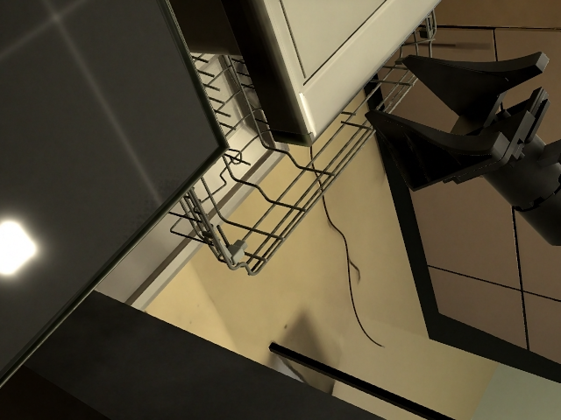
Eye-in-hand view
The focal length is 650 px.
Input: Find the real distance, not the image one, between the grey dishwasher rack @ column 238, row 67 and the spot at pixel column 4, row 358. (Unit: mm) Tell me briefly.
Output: Roughly 643 millimetres.
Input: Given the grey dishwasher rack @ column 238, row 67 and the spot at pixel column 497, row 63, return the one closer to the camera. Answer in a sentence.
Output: It's the spot at pixel column 497, row 63.
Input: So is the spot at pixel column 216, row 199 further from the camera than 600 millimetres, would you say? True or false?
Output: True.
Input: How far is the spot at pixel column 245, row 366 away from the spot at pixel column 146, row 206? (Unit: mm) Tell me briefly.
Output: ~373 millimetres
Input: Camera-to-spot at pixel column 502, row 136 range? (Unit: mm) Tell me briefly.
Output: 498 millimetres or so.
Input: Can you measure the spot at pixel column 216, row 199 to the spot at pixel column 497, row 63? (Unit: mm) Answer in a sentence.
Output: That's roughly 799 millimetres.
